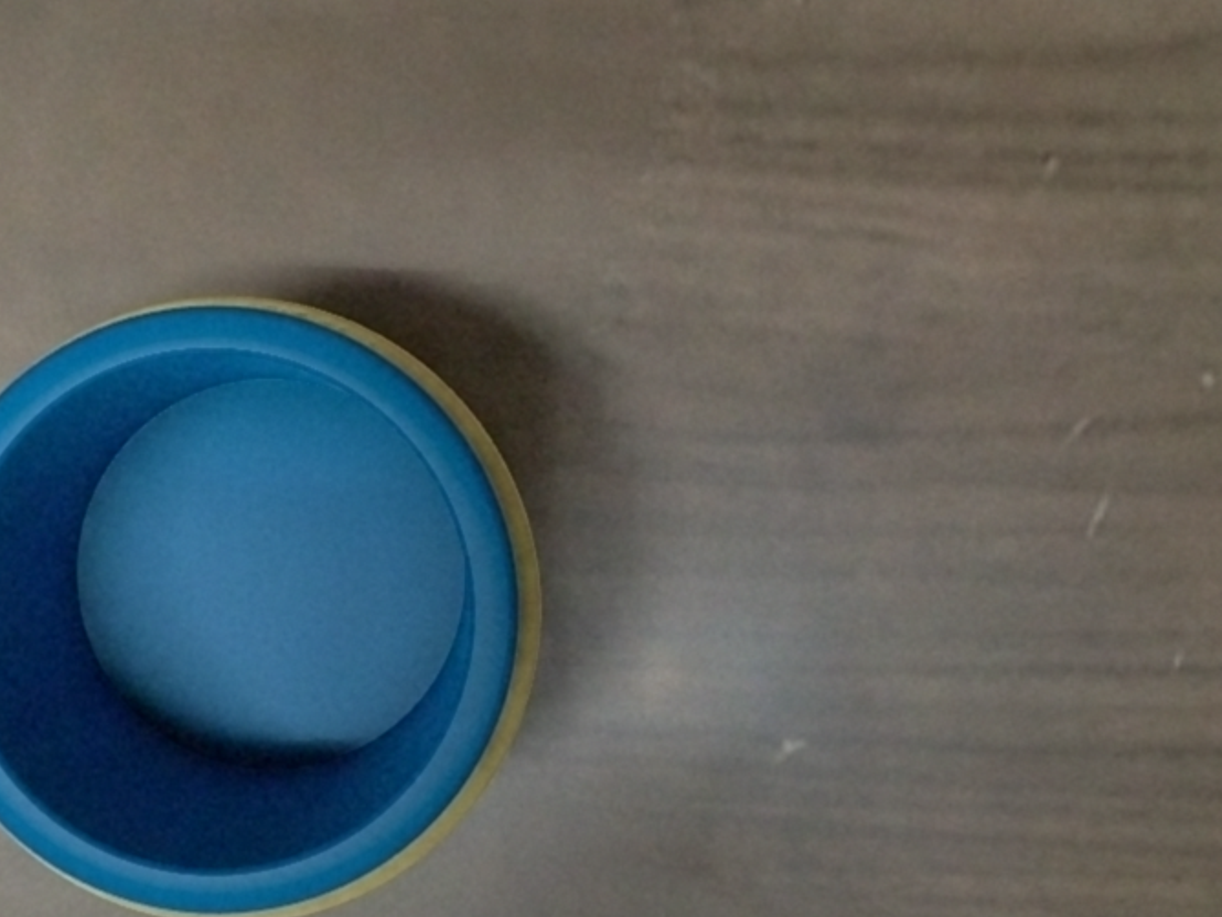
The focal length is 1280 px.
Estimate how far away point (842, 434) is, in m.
0.222
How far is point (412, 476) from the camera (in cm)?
21.0
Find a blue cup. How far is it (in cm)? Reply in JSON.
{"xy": [282, 551], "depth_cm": 21.0}
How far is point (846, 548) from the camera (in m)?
0.221
